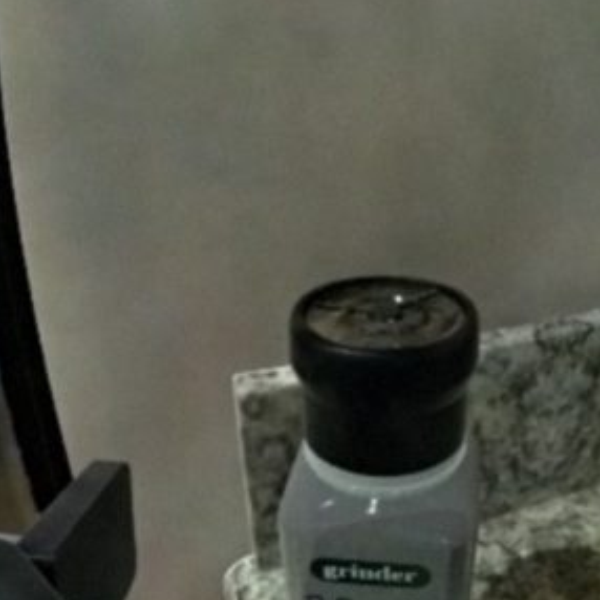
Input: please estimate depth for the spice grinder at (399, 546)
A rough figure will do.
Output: 7 inches
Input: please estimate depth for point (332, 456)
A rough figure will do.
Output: 7 inches
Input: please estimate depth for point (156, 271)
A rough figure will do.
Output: 11 inches
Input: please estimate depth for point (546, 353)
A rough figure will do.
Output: 12 inches
